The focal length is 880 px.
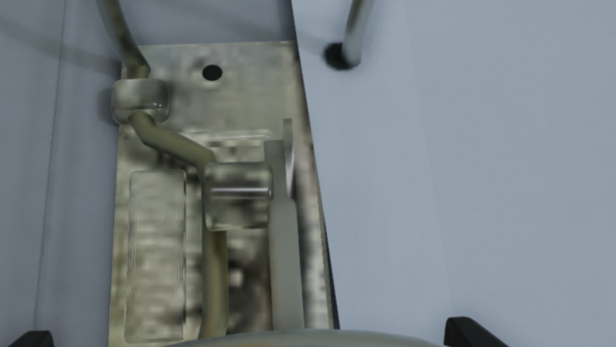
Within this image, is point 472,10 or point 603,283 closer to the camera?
point 603,283

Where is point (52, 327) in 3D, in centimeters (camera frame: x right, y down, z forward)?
(-4.2, 2.5, 14.3)

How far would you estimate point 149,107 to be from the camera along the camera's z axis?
0.521 feet

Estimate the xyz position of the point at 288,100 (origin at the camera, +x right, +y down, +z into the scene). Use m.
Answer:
(-0.004, -0.014, 0.166)

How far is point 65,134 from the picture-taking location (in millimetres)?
162

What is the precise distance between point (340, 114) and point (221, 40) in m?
0.030

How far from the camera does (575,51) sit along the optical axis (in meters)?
0.174

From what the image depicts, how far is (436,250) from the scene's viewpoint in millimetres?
150

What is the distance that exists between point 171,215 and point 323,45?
0.149 ft

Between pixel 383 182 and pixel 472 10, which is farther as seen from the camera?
pixel 472 10

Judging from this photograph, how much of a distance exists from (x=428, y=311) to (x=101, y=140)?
0.218 feet

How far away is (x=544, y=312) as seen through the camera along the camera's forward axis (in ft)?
0.477

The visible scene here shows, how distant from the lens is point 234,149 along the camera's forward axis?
0.160m

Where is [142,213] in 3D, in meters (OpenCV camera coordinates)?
(-0.029, 0.007, 0.151)

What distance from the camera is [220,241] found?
0.144 meters

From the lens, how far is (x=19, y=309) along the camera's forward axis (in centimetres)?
14.4

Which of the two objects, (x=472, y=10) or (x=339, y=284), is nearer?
(x=339, y=284)

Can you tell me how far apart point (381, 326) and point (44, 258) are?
0.190 feet

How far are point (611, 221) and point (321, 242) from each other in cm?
5.1

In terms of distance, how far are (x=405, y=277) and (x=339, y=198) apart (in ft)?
0.059

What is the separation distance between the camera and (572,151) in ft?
0.531
